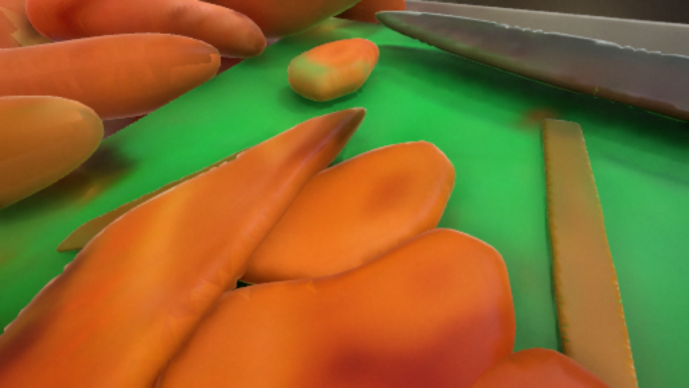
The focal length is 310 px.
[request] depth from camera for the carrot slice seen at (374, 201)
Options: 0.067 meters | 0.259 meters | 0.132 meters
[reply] 0.067 meters
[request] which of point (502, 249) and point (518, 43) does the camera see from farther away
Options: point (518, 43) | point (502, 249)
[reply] point (518, 43)
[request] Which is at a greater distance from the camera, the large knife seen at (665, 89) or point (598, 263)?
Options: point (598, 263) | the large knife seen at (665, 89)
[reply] the large knife seen at (665, 89)
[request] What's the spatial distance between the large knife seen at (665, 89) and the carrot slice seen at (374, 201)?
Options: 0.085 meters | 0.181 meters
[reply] 0.085 meters
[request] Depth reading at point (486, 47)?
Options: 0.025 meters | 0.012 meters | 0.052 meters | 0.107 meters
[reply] 0.107 meters
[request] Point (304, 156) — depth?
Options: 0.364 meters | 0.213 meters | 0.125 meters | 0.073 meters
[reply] 0.073 meters
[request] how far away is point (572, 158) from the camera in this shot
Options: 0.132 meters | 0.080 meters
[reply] 0.080 meters
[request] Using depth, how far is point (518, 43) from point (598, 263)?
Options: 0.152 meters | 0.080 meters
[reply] 0.080 meters
